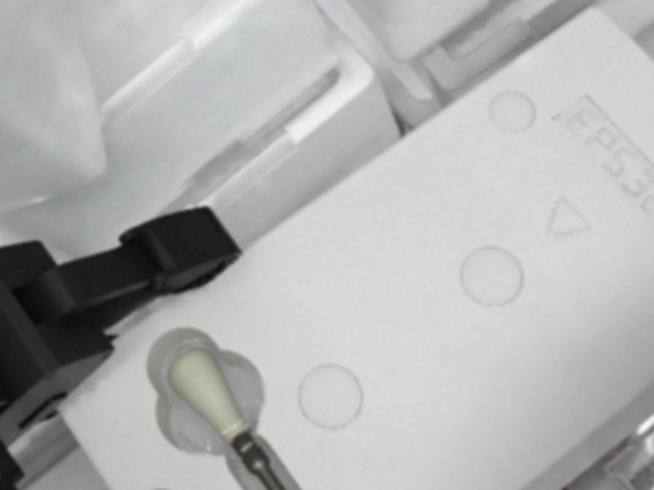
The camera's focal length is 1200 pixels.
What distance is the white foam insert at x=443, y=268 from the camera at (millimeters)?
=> 555
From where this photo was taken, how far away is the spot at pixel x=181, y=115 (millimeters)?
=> 545
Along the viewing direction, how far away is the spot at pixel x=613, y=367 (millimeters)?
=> 531
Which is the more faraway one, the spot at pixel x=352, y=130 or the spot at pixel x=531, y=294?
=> spot at pixel x=352, y=130
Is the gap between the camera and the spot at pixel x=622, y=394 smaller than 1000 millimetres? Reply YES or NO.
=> YES
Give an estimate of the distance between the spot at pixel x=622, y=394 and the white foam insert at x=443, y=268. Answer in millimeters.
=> 98
